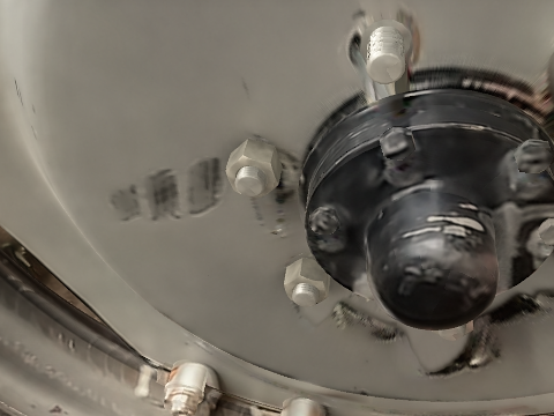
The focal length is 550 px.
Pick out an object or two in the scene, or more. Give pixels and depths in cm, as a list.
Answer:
- black wheel hub [382,227]: 20.6 cm
- wheel stud [390,65]: 17.8 cm
- lug nut [269,158]: 22.0 cm

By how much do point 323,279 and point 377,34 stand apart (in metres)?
0.12

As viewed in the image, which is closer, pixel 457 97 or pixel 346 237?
pixel 457 97

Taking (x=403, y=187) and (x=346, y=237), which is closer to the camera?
(x=403, y=187)

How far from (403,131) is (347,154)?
0.081 ft

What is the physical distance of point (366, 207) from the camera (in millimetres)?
216

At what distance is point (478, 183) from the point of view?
20.0 cm

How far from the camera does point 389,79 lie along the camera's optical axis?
0.594ft

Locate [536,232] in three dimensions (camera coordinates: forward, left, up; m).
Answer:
(0.211, -0.098, -0.009)

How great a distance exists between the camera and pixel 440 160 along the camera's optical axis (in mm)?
196

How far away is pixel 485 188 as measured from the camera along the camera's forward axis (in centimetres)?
20.1

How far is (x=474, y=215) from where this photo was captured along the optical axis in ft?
0.65

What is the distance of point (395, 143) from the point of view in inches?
7.43

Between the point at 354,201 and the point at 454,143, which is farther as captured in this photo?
the point at 354,201

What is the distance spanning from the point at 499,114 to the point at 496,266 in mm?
54

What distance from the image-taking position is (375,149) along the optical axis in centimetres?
19.8

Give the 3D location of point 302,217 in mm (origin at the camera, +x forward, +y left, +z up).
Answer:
(249, -12, -4)

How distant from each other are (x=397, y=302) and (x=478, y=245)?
0.03m
